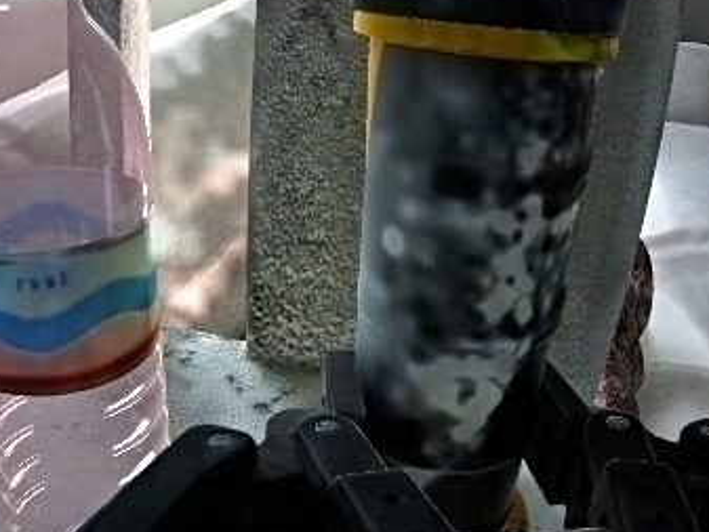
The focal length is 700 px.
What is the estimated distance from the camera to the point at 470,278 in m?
0.122

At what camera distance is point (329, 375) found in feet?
0.488

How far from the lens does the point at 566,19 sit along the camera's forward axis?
10.1cm

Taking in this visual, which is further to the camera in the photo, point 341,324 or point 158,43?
point 158,43

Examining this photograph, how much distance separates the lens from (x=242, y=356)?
35.3cm

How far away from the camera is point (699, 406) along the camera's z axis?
608 millimetres

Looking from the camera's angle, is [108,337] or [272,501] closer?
[272,501]

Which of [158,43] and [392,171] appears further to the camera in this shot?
[158,43]

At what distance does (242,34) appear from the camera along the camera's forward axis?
2.579 feet

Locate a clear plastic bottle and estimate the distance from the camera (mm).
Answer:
(62, 238), 139 mm

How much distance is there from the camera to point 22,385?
0.149 metres

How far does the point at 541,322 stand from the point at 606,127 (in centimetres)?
15.9

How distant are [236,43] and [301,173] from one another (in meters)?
0.525

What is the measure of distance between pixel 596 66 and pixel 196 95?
2.033 ft

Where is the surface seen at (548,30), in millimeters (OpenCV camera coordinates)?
(30, -36, 101)

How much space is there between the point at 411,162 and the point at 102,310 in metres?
0.080

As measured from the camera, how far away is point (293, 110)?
0.294 meters

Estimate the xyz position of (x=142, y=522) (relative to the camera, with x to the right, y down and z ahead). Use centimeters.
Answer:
(-2.9, 3.5, 8.9)
